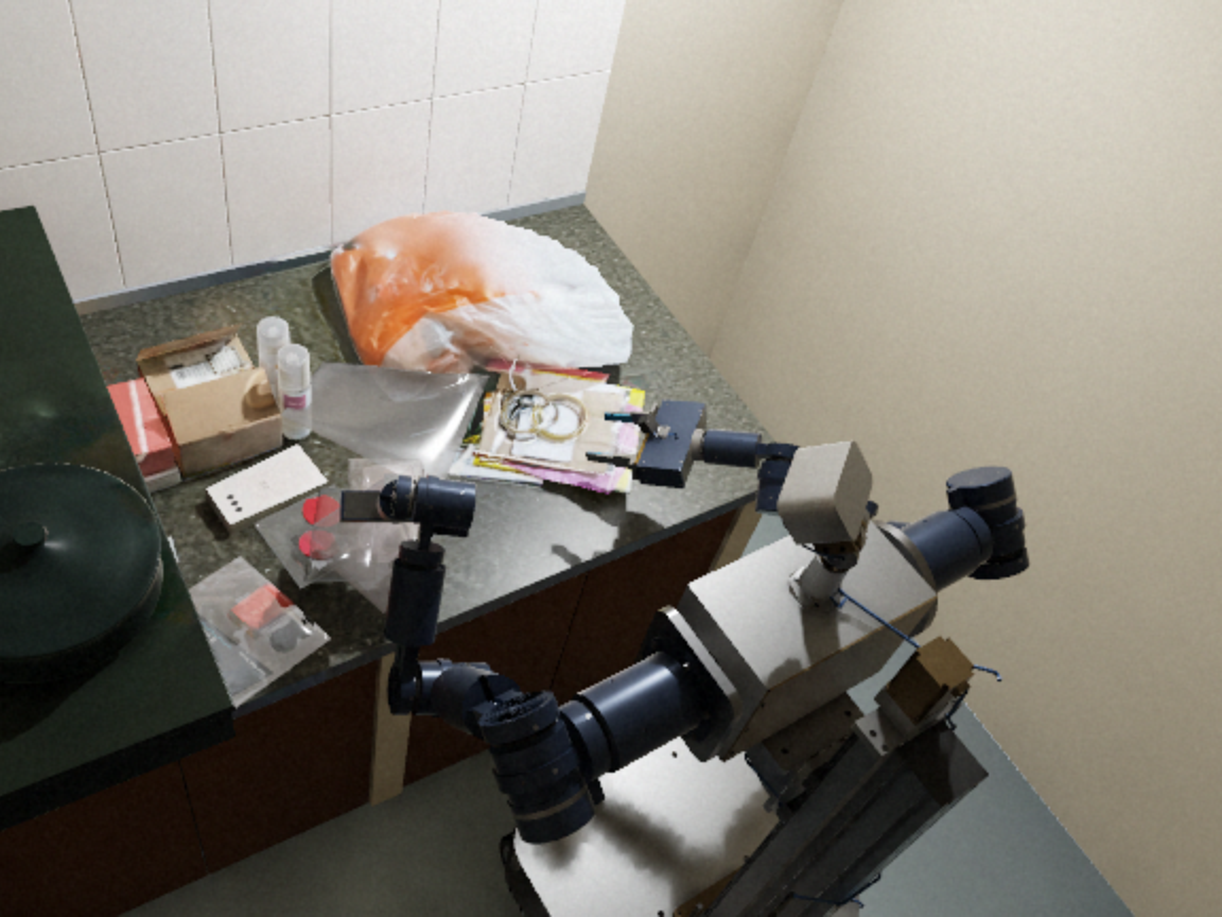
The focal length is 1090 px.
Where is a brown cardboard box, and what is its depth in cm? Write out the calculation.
Location: (225, 406)
Opposite edges: (189, 337), (234, 462)
Size in pixels = sqrt((234 - 189)^2 + (462 - 337)^2) = 133 px
Actual size: about 22.5 cm
Distance = focal length * actual size / size in pixels = 1090 * 22.5 / 133 = 184.4 cm
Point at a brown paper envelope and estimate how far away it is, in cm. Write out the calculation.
Location: (599, 438)
Opposite edges: (490, 408), (610, 430)
Size in pixels = sqrt((610 - 490)^2 + (430 - 408)^2) = 122 px
Actual size: about 22.4 cm
Distance = focal length * actual size / size in pixels = 1090 * 22.4 / 122 = 200.1 cm
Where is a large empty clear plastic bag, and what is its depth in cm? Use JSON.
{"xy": [393, 412], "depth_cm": 191.2}
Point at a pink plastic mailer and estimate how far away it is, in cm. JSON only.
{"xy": [592, 482], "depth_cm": 192.0}
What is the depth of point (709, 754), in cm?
136.7
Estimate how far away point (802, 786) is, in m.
1.437
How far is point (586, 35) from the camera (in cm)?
212.0
